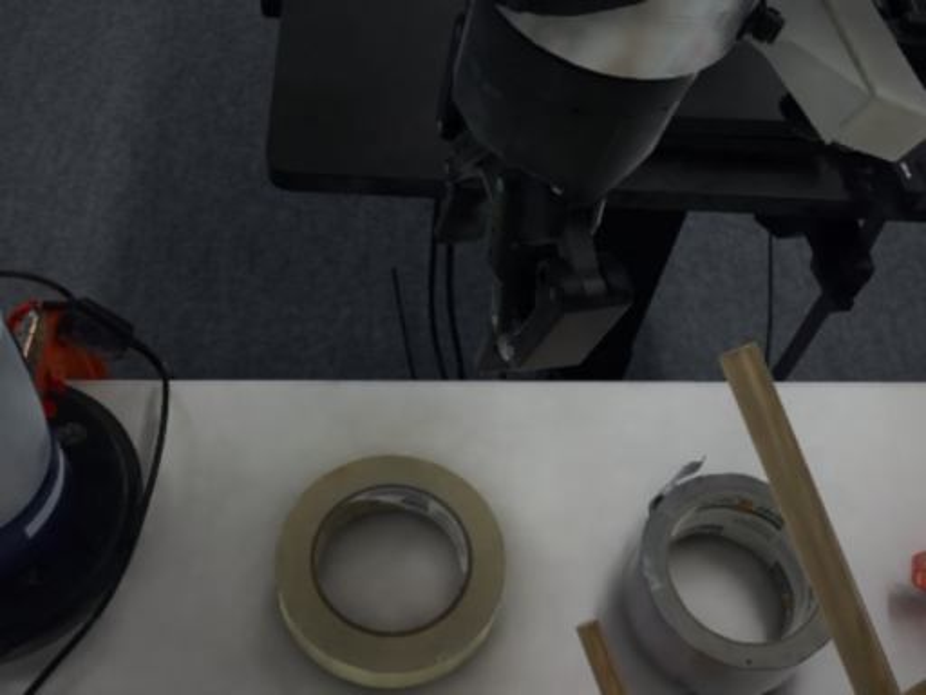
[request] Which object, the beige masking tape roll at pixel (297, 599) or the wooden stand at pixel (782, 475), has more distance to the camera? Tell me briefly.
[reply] The beige masking tape roll is deeper.
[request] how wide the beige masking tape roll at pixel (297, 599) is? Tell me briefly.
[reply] Close to 115 millimetres.
